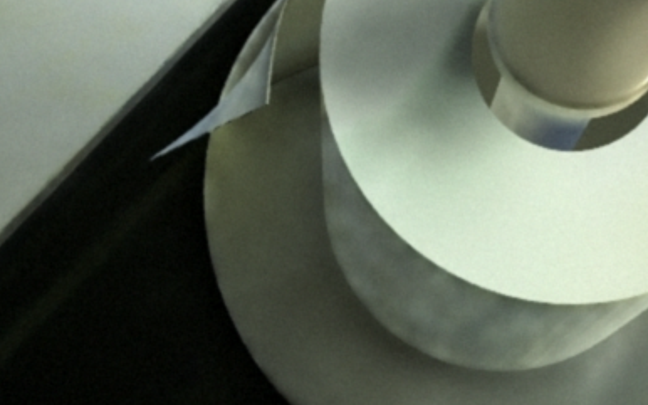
If I'm looking through this camera, how far away is pixel column 543, row 224? A rough figure will do. Tell me briefly.
Answer:
It's roughly 67 centimetres from the lens.
distance camera pixel column 240, row 64
A rough figure will do. Tell me briefly.
Answer:
Somewhere near 96 centimetres.
Camera distance of pixel column 566, row 360? A rough figure will do. Tell me briefly.
Answer:
I'd say 95 centimetres.
depth of pixel column 511, row 395
A rough figure will do. Tell me briefly.
Answer:
Its depth is about 95 centimetres.
What's the range from the camera to pixel column 287, row 224? A rough figure will do. Tell me briefly.
Answer:
It's roughly 95 centimetres from the lens.
What is the depth value of pixel column 482, row 138? A rough figure will do. Tell me briefly.
Answer:
Somewhere near 67 centimetres.
Quick check: how far is pixel column 287, row 224 from pixel column 566, row 360? A rough figure will do. Tell me briefly.
Answer:
Around 9 centimetres, point to point.
Could you estimate how far pixel column 205, row 399 is from the camera? A rough figure will do. Tell me briefly.
Answer:
96 centimetres or so.
